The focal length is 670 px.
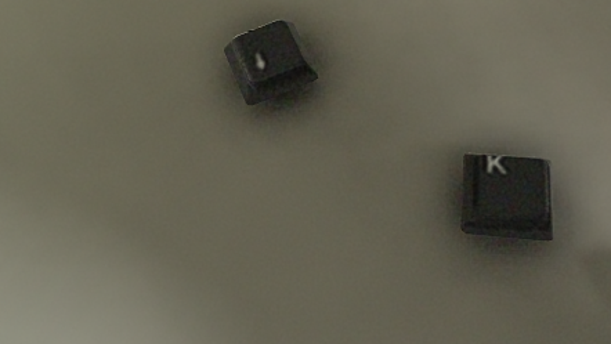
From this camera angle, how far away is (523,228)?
132mm

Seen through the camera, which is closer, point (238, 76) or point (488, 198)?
point (488, 198)

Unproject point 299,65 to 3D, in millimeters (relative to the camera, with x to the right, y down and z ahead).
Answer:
(-1, -24, 149)

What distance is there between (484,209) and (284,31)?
0.06 m

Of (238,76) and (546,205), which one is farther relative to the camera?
(238,76)

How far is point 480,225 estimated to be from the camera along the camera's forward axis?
13.3 cm

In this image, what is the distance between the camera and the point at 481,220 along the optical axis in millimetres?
132

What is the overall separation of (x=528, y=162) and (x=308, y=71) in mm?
51

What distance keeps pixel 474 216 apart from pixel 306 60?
0.167 feet

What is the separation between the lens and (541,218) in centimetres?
13.0

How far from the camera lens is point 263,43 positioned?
0.15 m

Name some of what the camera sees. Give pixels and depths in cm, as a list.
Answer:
- arrow keycap (268, 65): 15.0 cm

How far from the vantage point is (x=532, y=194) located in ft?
0.43

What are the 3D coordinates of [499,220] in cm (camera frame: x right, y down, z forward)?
(3.8, 0.9, 13.1)

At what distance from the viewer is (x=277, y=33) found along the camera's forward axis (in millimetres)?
153

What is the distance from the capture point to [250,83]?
14.8cm
